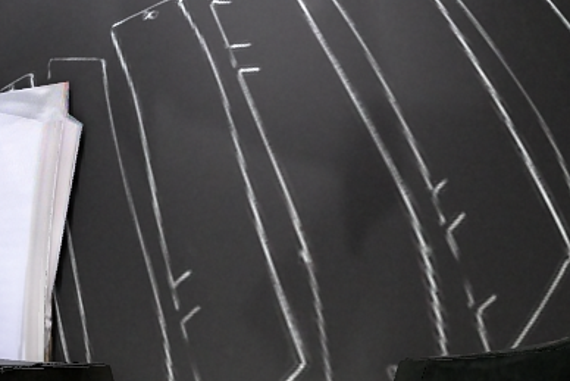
Wrist camera up/down from the tool axis toward the spot at pixel x=370, y=36: Up.
the spot at pixel x=47, y=252 distance along gripper axis: 9.7 cm.
required lateral move for the spot at pixel x=47, y=252: Left.
